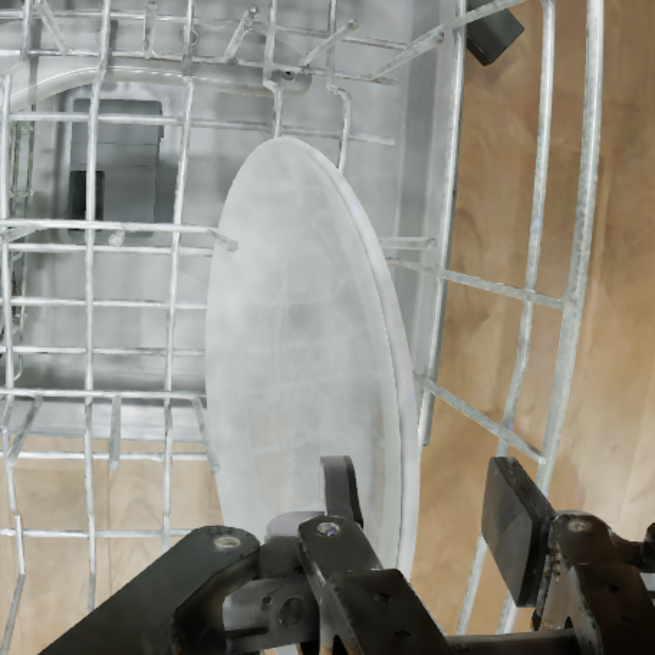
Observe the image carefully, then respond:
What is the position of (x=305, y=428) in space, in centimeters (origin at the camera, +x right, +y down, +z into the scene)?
(-0.8, 3.6, 24.3)

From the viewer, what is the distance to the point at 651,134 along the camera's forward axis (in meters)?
1.037

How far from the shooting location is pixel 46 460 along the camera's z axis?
900mm

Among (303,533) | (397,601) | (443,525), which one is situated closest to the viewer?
(397,601)

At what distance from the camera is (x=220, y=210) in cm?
71.2

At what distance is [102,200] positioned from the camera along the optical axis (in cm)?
68.1

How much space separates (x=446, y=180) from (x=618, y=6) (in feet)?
3.055

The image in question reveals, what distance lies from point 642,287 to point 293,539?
1108 mm

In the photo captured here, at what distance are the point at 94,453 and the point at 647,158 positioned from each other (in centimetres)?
103.7

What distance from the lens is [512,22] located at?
85.3 centimetres

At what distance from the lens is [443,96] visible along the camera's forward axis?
70.9 cm

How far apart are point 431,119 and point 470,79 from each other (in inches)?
11.32

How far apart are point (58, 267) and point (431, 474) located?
65.0 cm

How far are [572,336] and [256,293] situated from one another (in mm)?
135

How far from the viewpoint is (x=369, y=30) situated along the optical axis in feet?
2.322

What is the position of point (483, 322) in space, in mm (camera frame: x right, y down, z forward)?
(238, -8, 1021)

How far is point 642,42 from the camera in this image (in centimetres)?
100.4

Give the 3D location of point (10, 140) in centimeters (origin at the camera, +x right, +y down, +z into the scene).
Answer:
(-24.4, -14.7, 47.5)

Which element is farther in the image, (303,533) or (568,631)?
(303,533)

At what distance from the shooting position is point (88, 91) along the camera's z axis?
2.189ft

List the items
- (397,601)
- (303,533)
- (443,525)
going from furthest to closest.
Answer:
(443,525), (303,533), (397,601)

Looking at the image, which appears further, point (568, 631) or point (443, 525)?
point (443, 525)
